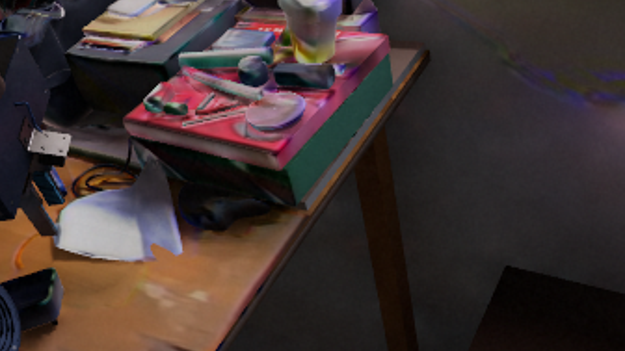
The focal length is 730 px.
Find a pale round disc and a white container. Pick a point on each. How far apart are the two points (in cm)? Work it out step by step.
Pale round disc: pixel (285, 106), depth ≈ 75.1 cm
White container: pixel (315, 38), depth ≈ 80.6 cm
Gap across the image ≈ 8.7 cm
Depth gap = 80.6 − 75.1 = 5.5 cm
Total distance = √(gap across the image² + depth gap²) = √(8.7² + 5.5²) = 10.3 cm
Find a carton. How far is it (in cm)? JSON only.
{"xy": [315, 156], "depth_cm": 75.9}
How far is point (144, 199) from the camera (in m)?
0.821
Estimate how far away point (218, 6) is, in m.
0.976
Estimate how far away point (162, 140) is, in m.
0.809
